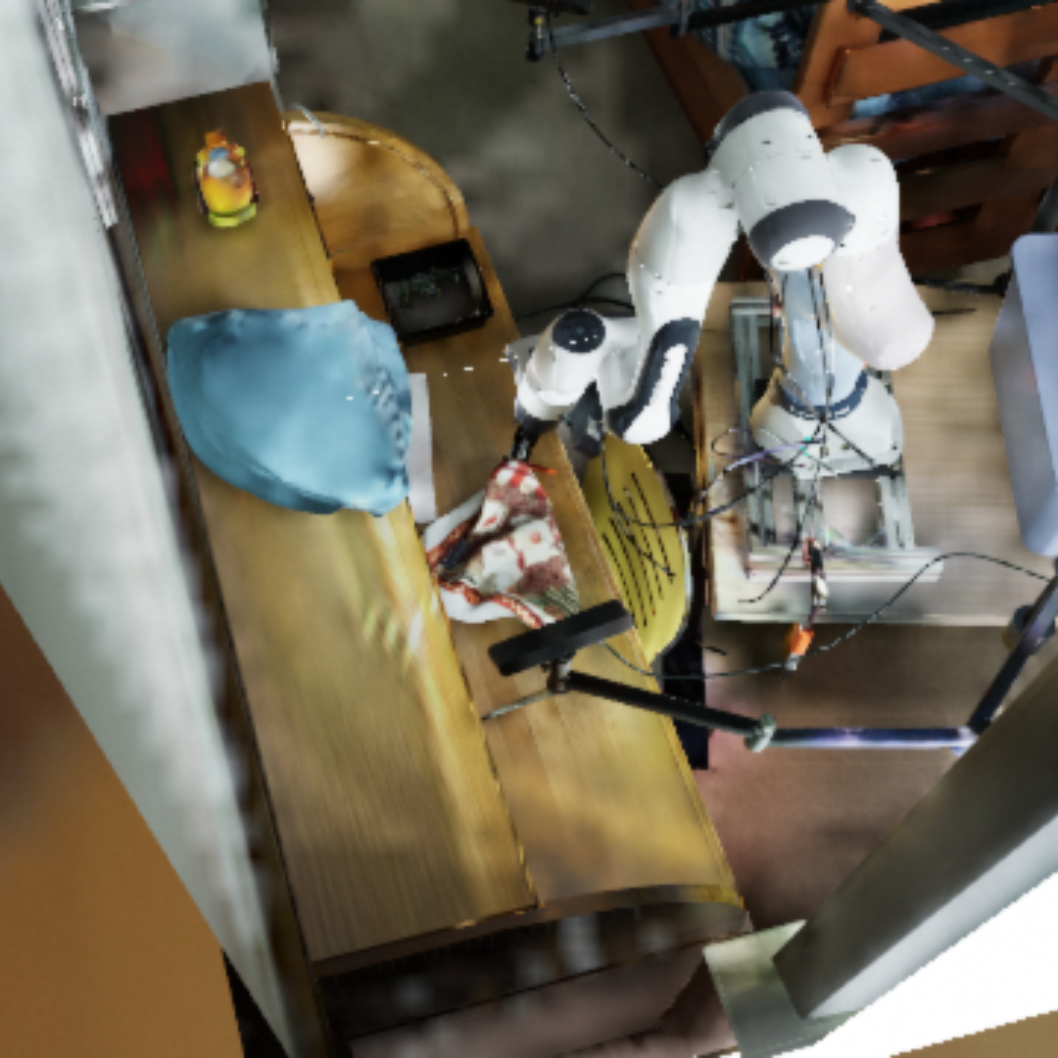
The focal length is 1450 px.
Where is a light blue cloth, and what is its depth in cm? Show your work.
Position in the image: (268, 374)
Edges: (179, 422), (411, 404)
Size in the image = √((411 - 179)² + (422 - 404)²) = 233 px
True size ≈ 29.6 cm
Depth = focal length × true size / size in the image = 1450 × 29.6 / 233 = 184.2 cm
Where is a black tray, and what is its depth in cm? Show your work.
Position in the image: (456, 321)
Edges: (385, 306), (481, 278)
Size in the image = √((481 - 385)² + (306 - 278)²) = 100 px
True size ≈ 16.7 cm
Depth = focal length × true size / size in the image = 1450 × 16.7 / 100 = 242.2 cm
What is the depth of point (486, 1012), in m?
2.018
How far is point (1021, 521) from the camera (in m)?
2.144
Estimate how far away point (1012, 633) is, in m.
2.091
